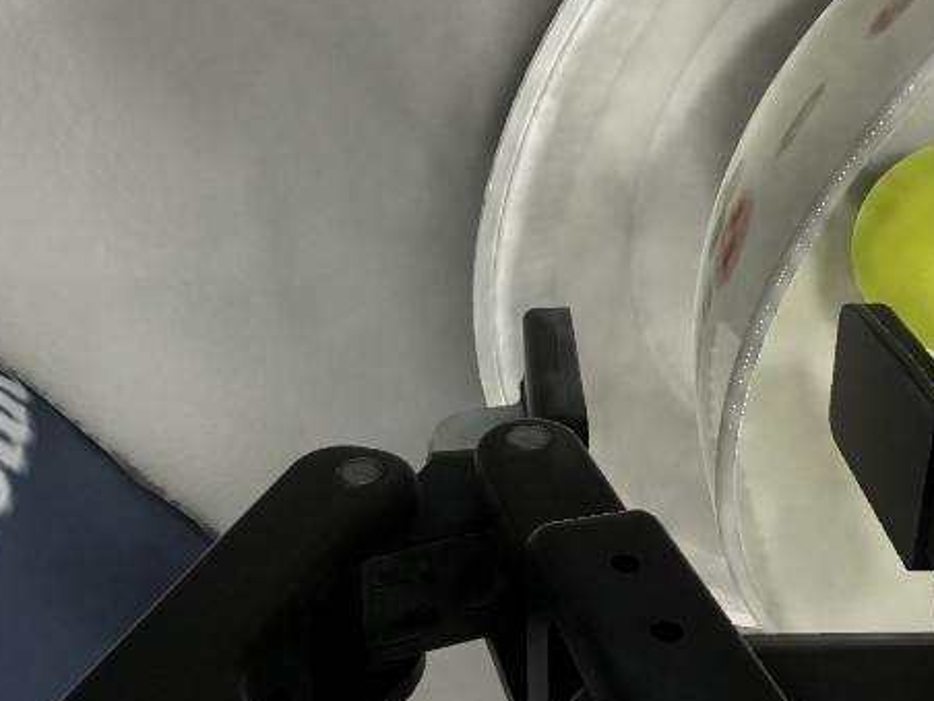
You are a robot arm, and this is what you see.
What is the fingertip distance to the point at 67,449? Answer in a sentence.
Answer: From the end effector fingertips to the point at 67,449 it is 13.5 centimeters.
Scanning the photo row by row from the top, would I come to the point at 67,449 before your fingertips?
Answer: Nope.
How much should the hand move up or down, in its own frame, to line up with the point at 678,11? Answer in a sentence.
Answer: For the arm to point straight at the point at 678,11, its up/down shift in the gripper frame is 4.5 centimeters up.
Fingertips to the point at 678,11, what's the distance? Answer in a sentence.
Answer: The gap between the jaw tips and the point at 678,11 is about 6.3 centimeters.
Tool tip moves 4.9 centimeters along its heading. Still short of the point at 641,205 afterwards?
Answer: yep
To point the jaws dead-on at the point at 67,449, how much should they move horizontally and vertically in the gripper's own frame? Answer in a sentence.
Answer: Aligning the claw with the point at 67,449 in the gripper's own frame takes 11.8 centimeters to the left and 4.4 centimeters down.
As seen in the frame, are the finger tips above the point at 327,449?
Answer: Yep.
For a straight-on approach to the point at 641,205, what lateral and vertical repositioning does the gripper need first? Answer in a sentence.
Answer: Before approaching the point at 641,205, the arm must first move 0.1 centimeters to the left and 0.4 centimeters up.
